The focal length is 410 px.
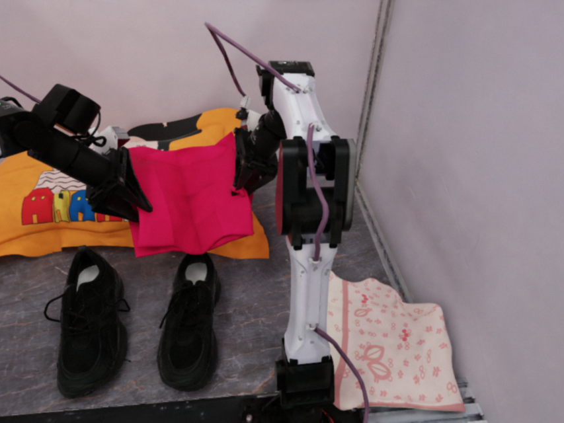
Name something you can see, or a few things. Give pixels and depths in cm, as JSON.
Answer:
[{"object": "black shoe", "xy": [189, 351], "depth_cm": 70.3}]

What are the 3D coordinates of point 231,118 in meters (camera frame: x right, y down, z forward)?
(-0.141, -0.259, 1.142)

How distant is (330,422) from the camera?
0.66m

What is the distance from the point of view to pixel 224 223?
774mm

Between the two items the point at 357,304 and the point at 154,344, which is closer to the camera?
the point at 154,344

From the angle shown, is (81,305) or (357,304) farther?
(357,304)

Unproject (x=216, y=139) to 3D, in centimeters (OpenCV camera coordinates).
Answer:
(-17.6, -19.5, 110.6)

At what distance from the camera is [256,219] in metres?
1.06

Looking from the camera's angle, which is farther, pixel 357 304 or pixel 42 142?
pixel 357 304

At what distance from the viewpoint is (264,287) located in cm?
90.6

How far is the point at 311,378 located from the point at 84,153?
19.57 inches

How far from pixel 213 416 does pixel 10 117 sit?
540 millimetres

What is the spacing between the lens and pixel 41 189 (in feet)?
3.09

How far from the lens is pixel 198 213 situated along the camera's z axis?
0.81m

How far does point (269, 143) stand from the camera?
72.6 centimetres

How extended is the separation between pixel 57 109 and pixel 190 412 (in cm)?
52.3

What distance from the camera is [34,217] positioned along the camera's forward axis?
914 mm

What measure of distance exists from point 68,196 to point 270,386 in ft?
2.01
